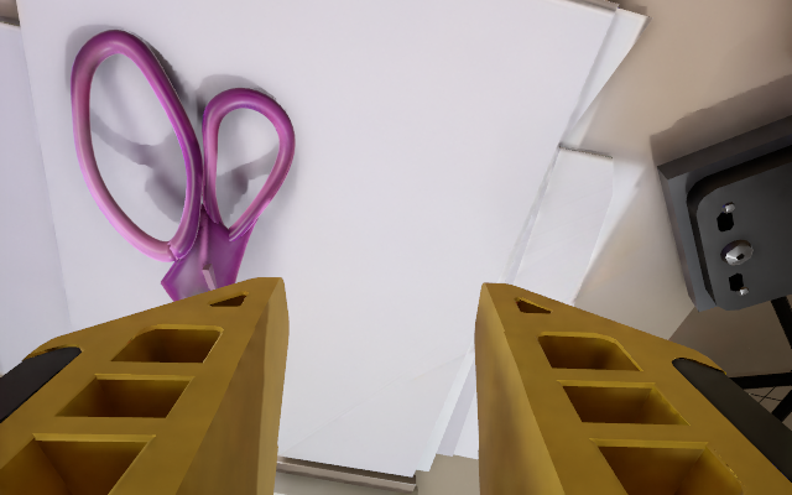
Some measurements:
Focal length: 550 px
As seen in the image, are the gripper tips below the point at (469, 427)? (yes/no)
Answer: No.
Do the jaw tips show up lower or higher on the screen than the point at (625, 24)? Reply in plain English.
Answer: The jaw tips are lower in the picture.
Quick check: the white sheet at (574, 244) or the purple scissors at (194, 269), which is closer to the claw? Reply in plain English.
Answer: Pretty sure it's the purple scissors.
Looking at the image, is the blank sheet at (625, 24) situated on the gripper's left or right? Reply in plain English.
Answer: The answer is right.
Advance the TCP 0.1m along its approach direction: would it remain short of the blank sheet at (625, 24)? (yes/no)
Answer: Yes
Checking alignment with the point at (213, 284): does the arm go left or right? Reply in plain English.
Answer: Looks like left.
